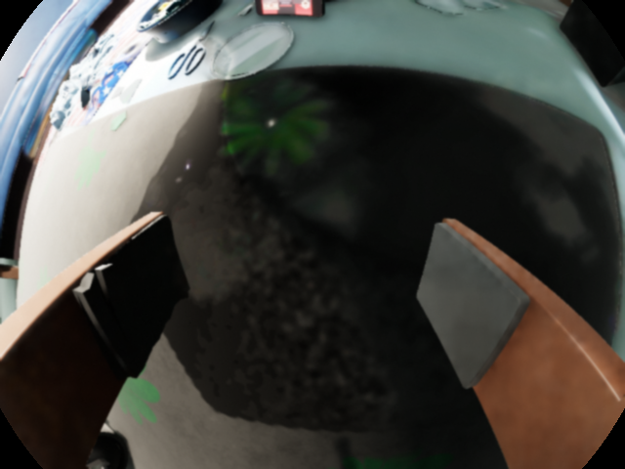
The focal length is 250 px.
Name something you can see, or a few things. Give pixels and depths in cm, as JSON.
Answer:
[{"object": "dark round container", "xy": [187, 10], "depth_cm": 34.8}, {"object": "scissors", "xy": [199, 41], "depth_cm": 38.3}, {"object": "clear round lid", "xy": [242, 50], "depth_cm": 34.8}]

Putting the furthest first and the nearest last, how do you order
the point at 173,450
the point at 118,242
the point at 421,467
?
1. the point at 173,450
2. the point at 421,467
3. the point at 118,242

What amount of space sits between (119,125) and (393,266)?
1.986ft

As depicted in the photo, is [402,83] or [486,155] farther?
[402,83]

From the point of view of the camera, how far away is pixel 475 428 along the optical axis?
0.618 ft

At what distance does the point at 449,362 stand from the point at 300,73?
1.385 feet

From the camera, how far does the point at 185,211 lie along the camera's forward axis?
31.0 cm

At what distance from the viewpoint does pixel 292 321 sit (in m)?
0.258

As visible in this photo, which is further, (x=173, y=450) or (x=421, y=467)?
(x=173, y=450)

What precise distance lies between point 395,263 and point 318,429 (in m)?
0.218

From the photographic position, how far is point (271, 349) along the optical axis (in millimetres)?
257

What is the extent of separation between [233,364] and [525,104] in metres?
0.546

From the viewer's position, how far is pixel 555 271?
19.7 cm

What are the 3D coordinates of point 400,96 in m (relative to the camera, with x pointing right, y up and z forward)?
(0.115, 0.180, 0.272)

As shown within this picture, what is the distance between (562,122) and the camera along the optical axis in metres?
0.213

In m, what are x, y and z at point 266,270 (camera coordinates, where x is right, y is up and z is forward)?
(-0.052, -0.040, 0.273)

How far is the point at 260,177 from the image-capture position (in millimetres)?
292

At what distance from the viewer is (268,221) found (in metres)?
0.281
